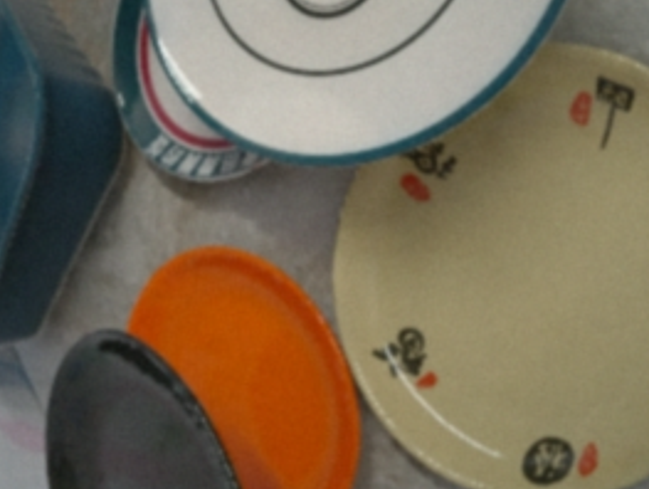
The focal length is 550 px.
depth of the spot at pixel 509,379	187 millimetres
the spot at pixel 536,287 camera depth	181 millimetres
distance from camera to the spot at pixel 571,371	174 millimetres
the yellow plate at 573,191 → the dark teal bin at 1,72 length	475 millimetres
